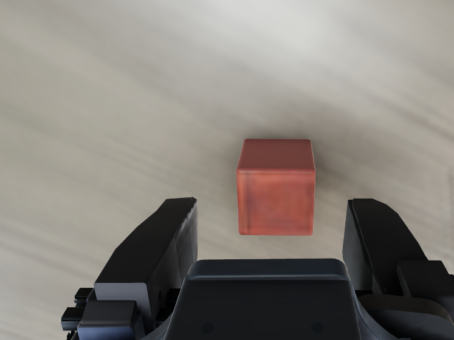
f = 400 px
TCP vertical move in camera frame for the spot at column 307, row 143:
up
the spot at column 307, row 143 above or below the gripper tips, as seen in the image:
above
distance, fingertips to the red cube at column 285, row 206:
12 mm
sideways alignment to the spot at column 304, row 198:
right by 12 mm
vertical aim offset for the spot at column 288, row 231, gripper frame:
down by 10 mm
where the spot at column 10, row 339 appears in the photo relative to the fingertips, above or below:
below
